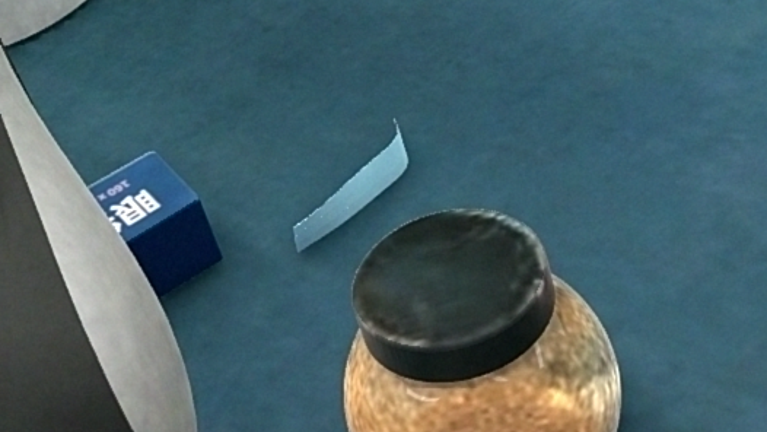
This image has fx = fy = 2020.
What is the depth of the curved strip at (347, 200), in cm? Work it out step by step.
Real size ≈ 6.3 cm
Edge pixels: (301, 250), (402, 142)
Apparent size = √((402 − 301)² + (250 − 142)²) = 148 px
Depth = focal length × real size ÷ apparent size = 2020 × 6.3 ÷ 148 = 86.0 cm
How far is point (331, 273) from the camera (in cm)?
80.9
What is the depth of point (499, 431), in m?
0.652
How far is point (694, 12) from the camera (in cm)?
88.6
